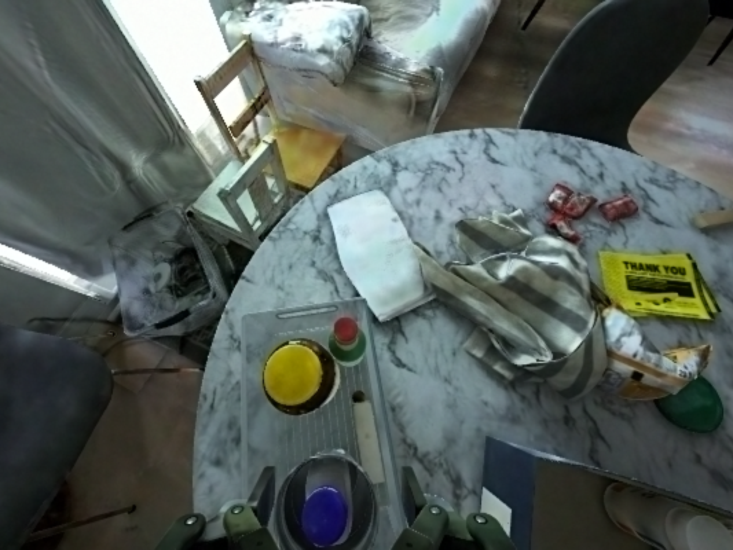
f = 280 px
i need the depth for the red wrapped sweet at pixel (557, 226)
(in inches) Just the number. 20.6
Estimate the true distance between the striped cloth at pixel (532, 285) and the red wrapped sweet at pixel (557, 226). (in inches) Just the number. 6.5
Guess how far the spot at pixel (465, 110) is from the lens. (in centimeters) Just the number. 169.5
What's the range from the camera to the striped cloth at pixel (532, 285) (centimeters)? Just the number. 43.3
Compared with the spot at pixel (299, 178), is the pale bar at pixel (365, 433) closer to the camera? Yes.
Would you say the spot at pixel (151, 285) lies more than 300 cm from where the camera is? No.
